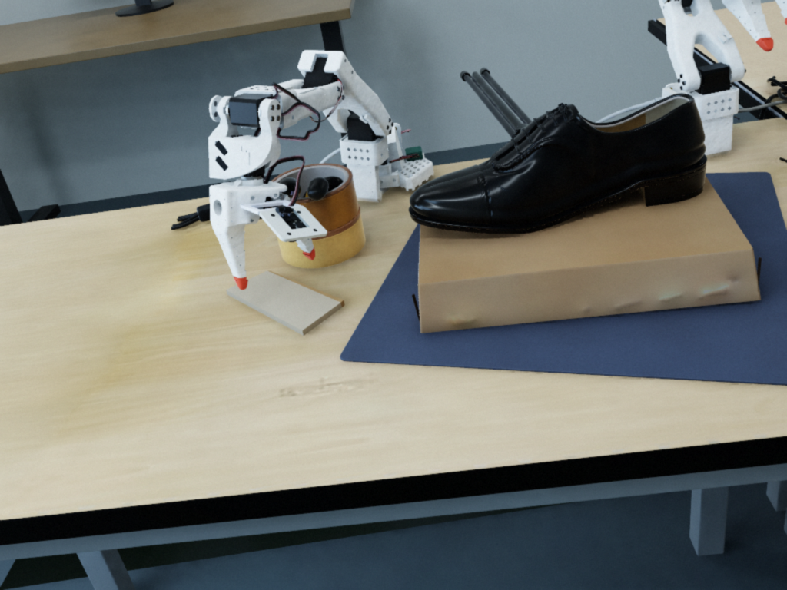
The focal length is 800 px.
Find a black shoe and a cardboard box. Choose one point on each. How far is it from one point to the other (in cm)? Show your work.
Black shoe: pixel (489, 194), depth ≈ 72.6 cm
Cardboard box: pixel (599, 247), depth ≈ 69.4 cm
Gap in the image plane ≈ 10.4 cm
Depth gap = 72.6 - 69.4 = 3.2 cm
Distance = sqrt(gap in the image plane^2 + depth gap^2) = sqrt(10.4^2 + 3.2^2) = 10.9 cm
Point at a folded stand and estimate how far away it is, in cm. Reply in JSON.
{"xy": [509, 124], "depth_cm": 109.7}
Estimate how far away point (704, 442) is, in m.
0.55
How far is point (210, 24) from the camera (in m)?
2.30
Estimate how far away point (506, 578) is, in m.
1.38
